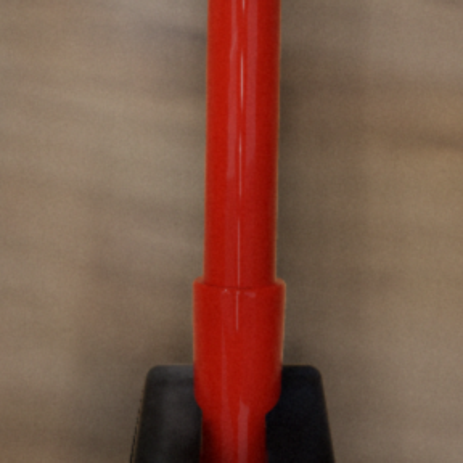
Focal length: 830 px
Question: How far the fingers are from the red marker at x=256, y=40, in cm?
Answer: My estimate: 4.7 cm.

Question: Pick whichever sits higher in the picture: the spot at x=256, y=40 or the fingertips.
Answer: In the picture, the spot at x=256, y=40 appears higher than the fingertips.

